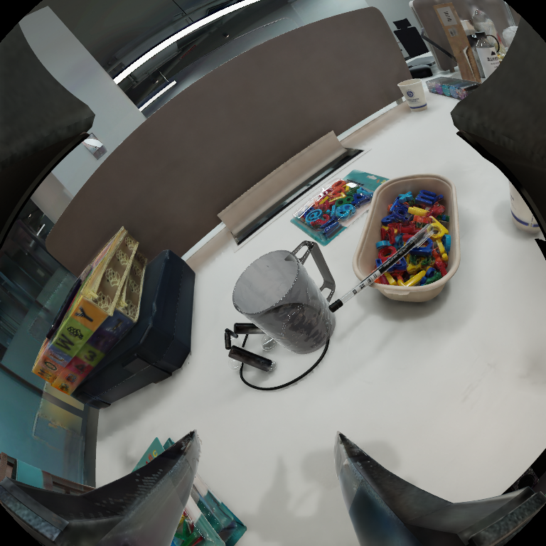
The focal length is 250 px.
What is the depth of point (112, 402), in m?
0.412
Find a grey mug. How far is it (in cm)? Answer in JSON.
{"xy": [281, 306], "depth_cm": 20.5}
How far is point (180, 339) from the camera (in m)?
0.370
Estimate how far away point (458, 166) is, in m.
0.299
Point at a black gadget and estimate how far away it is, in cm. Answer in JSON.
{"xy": [238, 362], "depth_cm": 29.1}
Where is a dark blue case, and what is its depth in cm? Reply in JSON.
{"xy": [167, 351], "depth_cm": 34.5}
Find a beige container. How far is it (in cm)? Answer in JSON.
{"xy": [367, 237], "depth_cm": 26.4}
